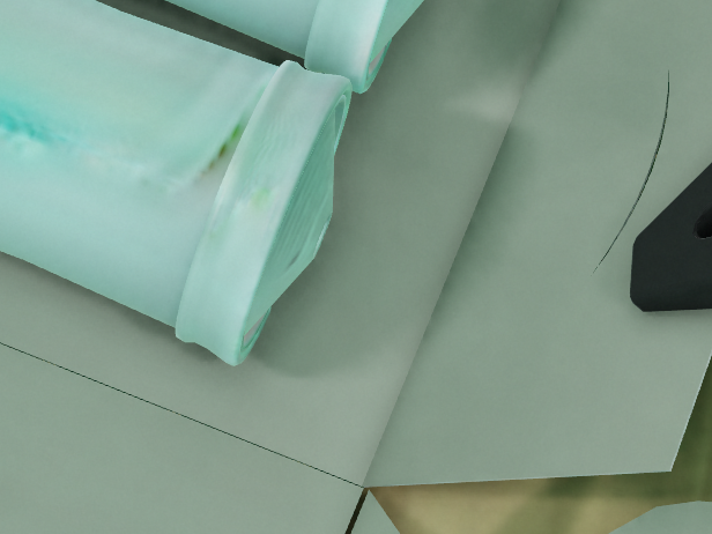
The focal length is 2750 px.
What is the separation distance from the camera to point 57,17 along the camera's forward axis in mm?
452

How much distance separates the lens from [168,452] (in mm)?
468

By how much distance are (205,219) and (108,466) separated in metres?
0.051

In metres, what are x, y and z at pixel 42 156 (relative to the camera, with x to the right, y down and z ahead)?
(-0.051, -0.018, 0.445)

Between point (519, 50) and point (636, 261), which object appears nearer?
point (636, 261)

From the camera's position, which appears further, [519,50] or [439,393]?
[519,50]

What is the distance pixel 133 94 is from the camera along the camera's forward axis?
445 mm

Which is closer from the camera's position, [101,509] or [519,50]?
[101,509]

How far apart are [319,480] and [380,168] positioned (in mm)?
62

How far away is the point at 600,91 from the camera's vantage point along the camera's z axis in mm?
493

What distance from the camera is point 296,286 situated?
486 millimetres

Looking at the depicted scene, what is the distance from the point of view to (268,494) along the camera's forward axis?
467mm

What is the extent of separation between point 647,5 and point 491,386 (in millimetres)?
82

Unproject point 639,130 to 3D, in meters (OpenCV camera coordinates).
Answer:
(0.049, -0.024, 0.479)

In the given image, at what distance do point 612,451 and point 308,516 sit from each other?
5.9cm

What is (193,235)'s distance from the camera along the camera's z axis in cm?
44.3

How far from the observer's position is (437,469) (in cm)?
46.0

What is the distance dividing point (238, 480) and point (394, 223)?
0.058m

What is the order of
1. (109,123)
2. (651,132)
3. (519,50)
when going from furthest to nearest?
1. (519,50)
2. (651,132)
3. (109,123)

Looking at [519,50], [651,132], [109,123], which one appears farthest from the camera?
[519,50]

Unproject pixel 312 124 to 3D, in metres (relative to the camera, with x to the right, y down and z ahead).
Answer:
(-0.007, -0.023, 0.444)

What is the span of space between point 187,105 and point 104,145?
0.015 m

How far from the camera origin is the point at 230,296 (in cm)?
44.4
